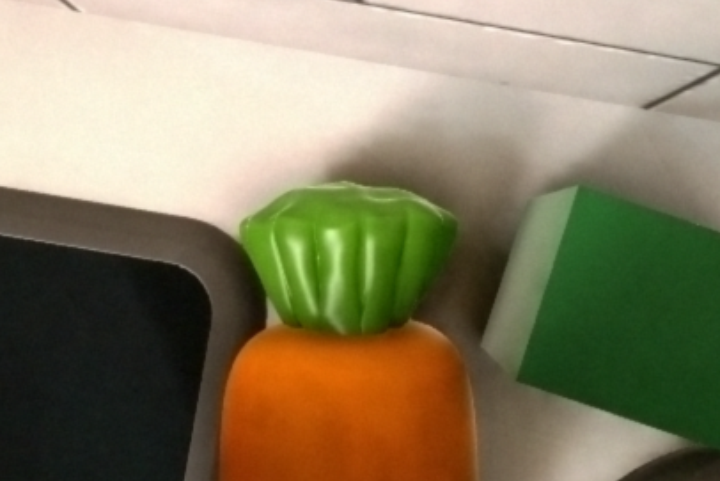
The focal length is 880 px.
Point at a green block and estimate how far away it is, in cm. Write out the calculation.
Pixel: (600, 275)
Endpoints: (631, 420), (697, 223)
Size in the image = √((697 - 631)² + (420 - 223)²) = 208 px
Real size ≈ 2.6 cm
Depth = focal length · real size / size in the image = 880 · 2.6 / 208 = 11.0 cm
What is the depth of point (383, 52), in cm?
14.2
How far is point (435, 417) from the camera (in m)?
0.115
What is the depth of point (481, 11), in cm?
10.9
